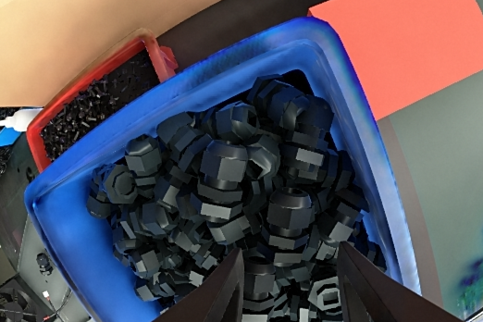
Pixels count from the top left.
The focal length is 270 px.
**how big is the black cable gland at (294, 209) lengthwise**
3.6 centimetres

